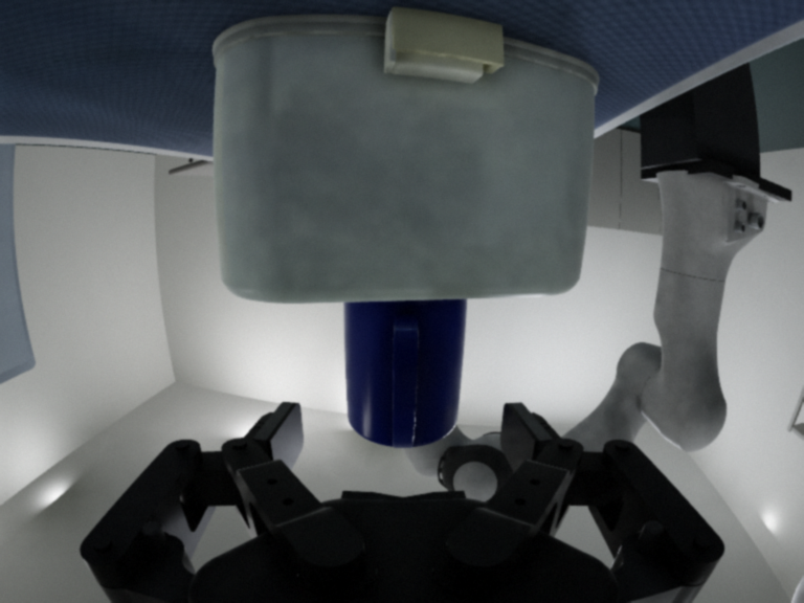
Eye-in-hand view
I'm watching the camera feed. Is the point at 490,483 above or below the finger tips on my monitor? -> The point at 490,483 appears below the finger tips in the picture.
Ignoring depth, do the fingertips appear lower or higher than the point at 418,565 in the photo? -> In the photo, the fingertips appear higher than the point at 418,565.
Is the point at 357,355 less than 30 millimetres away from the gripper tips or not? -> No.
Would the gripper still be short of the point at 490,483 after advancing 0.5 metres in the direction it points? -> No.
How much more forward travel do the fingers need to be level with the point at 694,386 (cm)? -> Approximately 19.5 centimetres.
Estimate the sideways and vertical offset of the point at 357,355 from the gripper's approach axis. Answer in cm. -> The sideways and vertical offset from the gripper's axis to the point at 357,355 is 2.3 centimetres to the left and 1.8 centimetres up.
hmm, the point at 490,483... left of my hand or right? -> Confirmed: right.
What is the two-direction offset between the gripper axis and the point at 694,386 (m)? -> Move the gripper 0.394 metres to the right and 0.085 metres down.
